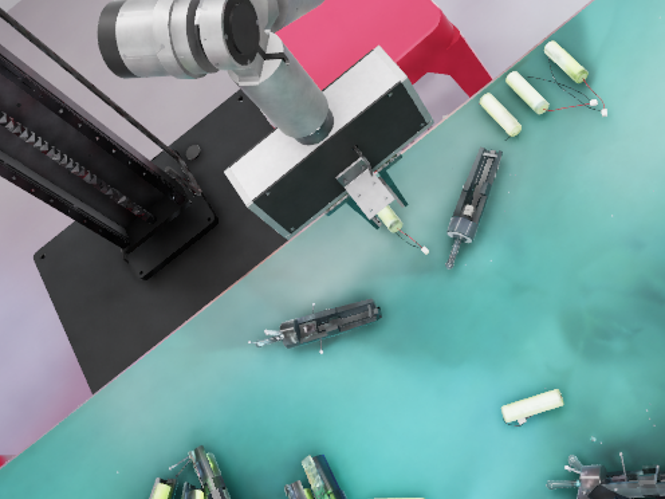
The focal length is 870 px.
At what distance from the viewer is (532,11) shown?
176.5 centimetres

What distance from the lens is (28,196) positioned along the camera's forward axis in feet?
6.983

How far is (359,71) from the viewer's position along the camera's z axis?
0.685m

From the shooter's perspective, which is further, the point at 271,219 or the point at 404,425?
the point at 404,425

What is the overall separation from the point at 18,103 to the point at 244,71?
711 millimetres

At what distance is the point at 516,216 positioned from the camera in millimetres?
818

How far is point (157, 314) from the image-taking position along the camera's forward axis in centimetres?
145.9

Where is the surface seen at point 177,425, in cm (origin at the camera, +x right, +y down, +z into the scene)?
(-15.5, 17.6, 88.0)

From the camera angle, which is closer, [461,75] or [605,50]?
[605,50]

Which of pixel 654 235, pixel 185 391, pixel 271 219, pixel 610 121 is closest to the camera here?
pixel 271 219

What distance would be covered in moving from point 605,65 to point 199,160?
864 mm

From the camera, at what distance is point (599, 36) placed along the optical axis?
2.790 ft

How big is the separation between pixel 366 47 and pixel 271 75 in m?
0.754

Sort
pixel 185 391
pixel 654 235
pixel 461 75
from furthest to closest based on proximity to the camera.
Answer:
1. pixel 461 75
2. pixel 185 391
3. pixel 654 235

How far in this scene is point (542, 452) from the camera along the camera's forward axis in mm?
736

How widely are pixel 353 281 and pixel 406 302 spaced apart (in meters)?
0.062

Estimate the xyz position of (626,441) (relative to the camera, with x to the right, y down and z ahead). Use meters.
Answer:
(0.241, 0.157, 0.713)

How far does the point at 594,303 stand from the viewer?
2.499 ft

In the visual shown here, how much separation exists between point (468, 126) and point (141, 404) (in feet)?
1.440

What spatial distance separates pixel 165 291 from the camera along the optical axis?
57.83 inches

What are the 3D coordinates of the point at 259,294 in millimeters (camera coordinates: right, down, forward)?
(-75, 46, 897)

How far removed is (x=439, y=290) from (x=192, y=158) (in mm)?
826

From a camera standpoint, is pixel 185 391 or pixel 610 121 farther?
pixel 185 391
